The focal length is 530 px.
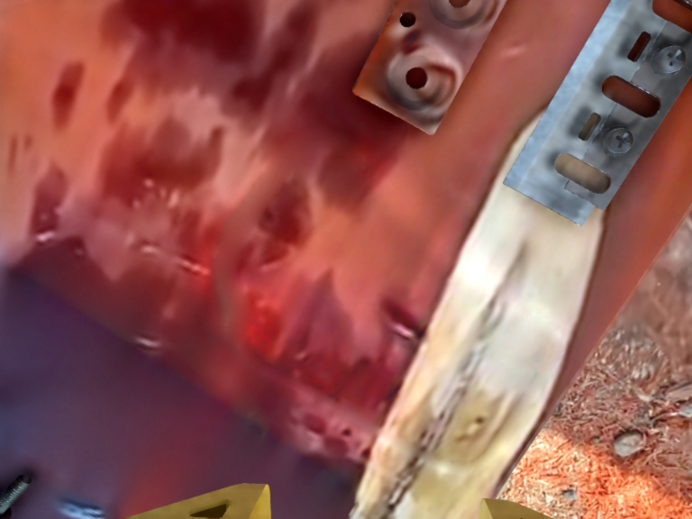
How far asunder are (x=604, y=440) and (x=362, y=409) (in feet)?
3.29

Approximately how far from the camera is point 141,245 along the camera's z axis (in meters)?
0.18

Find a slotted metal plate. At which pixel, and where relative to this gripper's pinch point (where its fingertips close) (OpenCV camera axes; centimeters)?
[615,124], offset (7.9, -8.3, 7.5)

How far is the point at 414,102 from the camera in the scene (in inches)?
6.55

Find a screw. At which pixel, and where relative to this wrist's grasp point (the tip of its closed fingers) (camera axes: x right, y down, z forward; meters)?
[6,496], offset (-0.132, 0.047, 0.111)

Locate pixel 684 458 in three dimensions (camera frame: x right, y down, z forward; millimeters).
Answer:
(637, 374, 998)

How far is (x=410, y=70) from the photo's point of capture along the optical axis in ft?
0.55

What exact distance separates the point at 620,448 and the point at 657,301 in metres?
0.29

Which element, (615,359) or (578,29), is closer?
(578,29)

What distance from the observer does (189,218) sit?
0.18 m

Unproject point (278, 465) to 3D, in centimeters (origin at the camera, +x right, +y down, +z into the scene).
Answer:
(-2.5, 7.7, 19.9)

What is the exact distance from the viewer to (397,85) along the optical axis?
0.17 m

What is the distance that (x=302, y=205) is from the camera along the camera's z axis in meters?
0.18

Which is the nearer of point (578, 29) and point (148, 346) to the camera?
point (578, 29)

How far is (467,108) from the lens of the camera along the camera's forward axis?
0.553 feet

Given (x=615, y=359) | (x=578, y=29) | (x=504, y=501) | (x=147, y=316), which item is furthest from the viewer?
(x=615, y=359)

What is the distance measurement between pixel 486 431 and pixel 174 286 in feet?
0.40

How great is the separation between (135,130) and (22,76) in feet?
0.13

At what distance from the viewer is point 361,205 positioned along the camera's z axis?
17.7 centimetres
